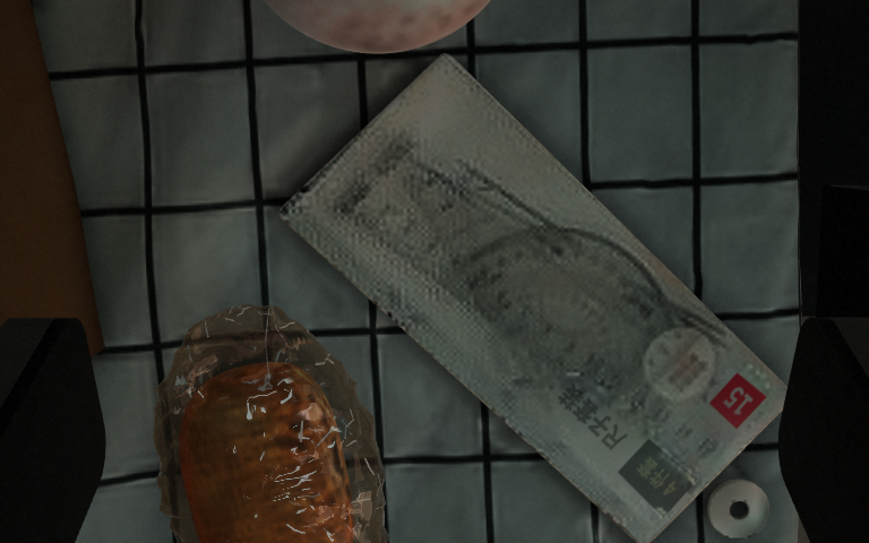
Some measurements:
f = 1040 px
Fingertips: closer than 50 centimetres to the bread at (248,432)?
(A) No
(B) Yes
B
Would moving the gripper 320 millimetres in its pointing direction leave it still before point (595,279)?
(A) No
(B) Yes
A
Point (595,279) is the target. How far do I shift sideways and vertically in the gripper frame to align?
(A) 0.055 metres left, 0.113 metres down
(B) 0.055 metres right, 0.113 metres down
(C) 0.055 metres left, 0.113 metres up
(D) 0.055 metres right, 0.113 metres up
B
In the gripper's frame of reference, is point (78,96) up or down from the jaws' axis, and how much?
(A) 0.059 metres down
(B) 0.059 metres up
A
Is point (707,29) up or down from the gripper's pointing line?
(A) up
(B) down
B
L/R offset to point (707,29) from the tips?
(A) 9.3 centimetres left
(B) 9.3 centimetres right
B
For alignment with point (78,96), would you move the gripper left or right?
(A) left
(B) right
A
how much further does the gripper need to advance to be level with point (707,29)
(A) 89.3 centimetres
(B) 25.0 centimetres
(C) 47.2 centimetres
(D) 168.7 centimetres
B
